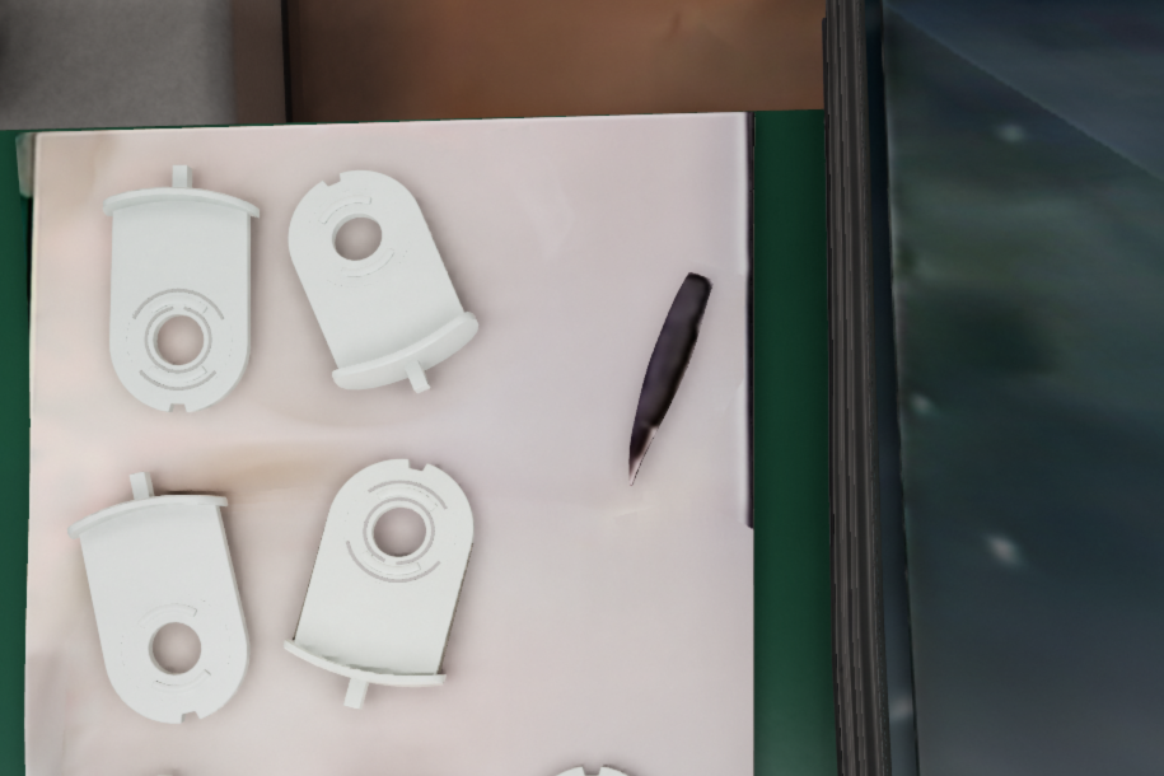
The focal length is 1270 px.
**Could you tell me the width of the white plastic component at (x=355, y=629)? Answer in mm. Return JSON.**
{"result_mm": 57}

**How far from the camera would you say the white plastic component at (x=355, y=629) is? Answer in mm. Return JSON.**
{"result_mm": 479}

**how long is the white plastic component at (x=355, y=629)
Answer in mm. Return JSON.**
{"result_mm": 97}

